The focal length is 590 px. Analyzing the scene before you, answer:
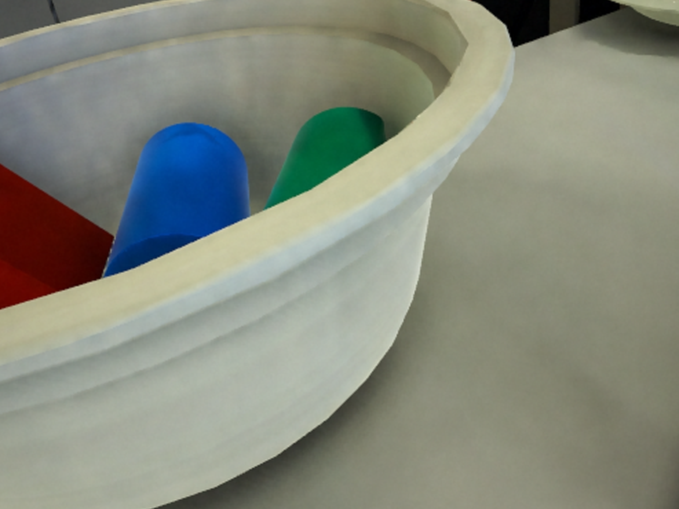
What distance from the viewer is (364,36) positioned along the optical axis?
144 mm

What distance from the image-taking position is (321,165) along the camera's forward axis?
0.381 ft

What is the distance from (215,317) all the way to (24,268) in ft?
0.23

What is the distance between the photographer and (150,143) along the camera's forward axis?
0.505 ft

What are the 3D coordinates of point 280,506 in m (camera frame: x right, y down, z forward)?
(-0.010, 0.043, 0.100)

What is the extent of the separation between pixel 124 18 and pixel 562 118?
0.471ft

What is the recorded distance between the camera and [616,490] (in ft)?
0.30

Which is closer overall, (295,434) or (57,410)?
(57,410)

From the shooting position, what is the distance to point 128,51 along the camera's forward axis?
0.17 meters

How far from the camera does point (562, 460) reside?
0.320 ft

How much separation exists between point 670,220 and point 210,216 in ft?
0.37

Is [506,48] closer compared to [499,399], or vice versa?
[506,48]

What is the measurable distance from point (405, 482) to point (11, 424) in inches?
2.39

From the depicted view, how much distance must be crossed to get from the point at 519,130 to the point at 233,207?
0.12m

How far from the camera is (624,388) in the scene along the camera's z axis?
0.11 m

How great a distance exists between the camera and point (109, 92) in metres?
0.17

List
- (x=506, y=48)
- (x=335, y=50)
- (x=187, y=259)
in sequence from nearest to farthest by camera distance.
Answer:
(x=187, y=259)
(x=506, y=48)
(x=335, y=50)

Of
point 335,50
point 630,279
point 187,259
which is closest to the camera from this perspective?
point 187,259

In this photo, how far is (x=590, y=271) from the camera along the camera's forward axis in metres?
0.14

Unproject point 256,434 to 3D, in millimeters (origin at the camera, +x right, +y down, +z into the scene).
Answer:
(-12, 27, 88)

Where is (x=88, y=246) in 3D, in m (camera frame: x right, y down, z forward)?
(-0.055, -0.002, 0.133)

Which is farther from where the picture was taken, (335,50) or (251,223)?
(335,50)

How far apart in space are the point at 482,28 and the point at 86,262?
3.63 inches
